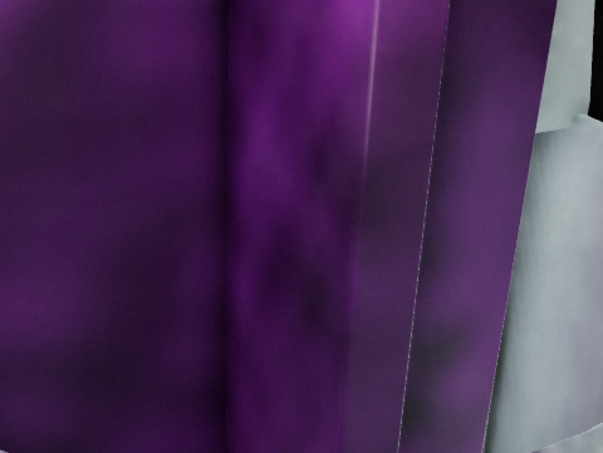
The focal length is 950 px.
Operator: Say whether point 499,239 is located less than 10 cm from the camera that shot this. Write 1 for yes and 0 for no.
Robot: 1
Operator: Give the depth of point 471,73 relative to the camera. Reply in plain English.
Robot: Point 471,73 sits 6.7 cm from the camera.
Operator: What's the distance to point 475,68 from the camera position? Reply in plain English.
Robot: Seen from the camera, point 475,68 lies at a depth of 6.7 cm.
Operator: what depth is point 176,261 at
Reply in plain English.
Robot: The z-distance from the camera to point 176,261 is 6.3 cm.
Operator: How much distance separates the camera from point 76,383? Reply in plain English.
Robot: Measured from the camera, point 76,383 is 6.3 cm away.
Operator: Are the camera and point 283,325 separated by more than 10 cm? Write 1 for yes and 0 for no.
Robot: 0
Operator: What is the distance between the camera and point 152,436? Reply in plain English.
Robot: Looking through the camera, point 152,436 is about 6.8 cm away.
